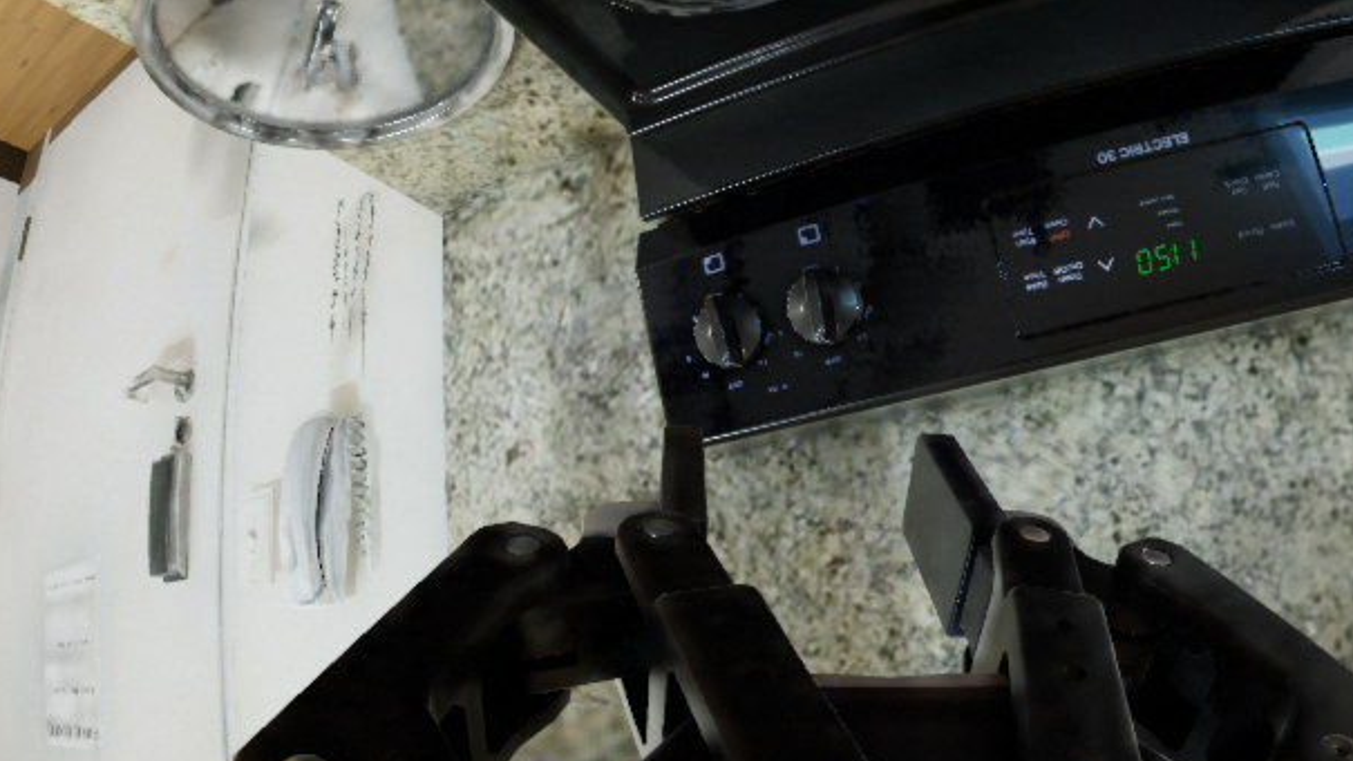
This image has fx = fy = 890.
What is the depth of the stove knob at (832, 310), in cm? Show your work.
Physical span: about 5.1 cm
Opposite edges: (791, 290), (858, 323)
Span in the image = sqrt((858 - 791)^2 + (323 - 290)^2) = 75 px
Depth = focal length * physical span / span in the image = 890 * 5.1 / 75 = 60.5 cm
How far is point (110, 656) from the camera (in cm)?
117.2
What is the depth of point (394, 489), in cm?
91.7
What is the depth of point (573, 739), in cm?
73.2
